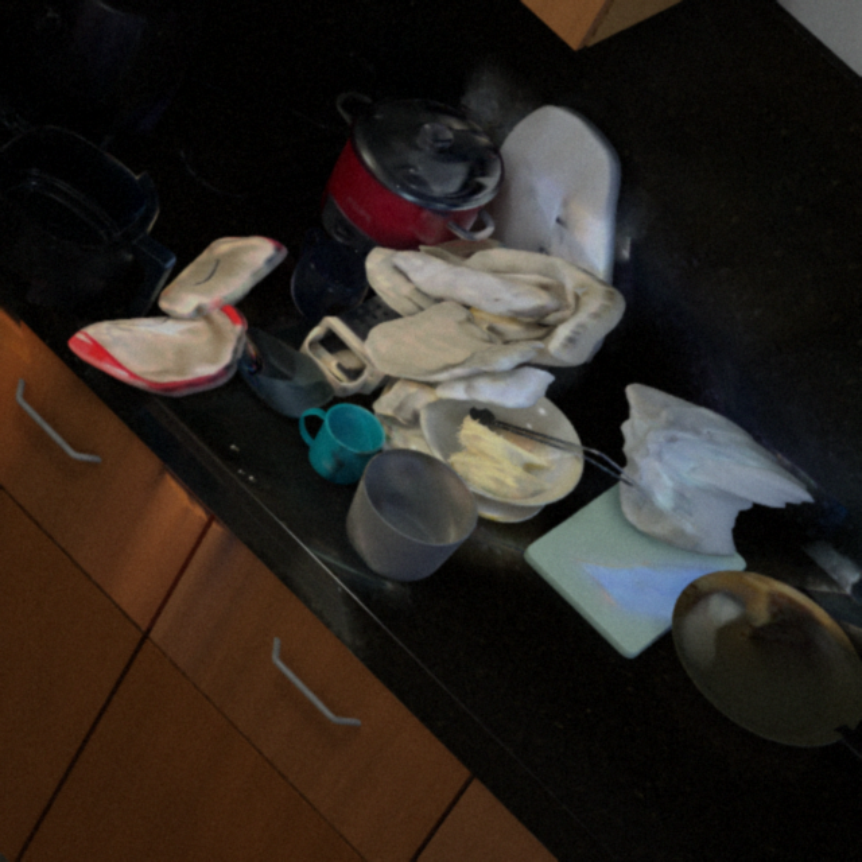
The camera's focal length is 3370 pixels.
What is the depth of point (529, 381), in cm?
399.7
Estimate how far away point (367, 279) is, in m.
4.098
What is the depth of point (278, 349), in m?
4.025
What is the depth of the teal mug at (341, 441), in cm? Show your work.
Physical size ≈ 9.3 cm
Endpoints: (308, 453), (383, 428)
Apparent size = √((383 - 308)² + (453 - 428)²) = 79 px
Depth = focal length × physical size / apparent size = 3370 × 9.3 / 79 = 396.7 cm
